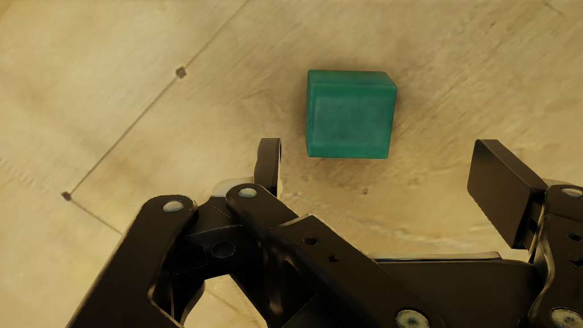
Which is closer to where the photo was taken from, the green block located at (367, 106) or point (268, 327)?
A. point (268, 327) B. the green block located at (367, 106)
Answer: A. point (268, 327)
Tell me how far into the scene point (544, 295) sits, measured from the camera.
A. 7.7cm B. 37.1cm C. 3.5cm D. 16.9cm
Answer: A. 7.7cm
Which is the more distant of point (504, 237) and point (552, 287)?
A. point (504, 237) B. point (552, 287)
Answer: A. point (504, 237)
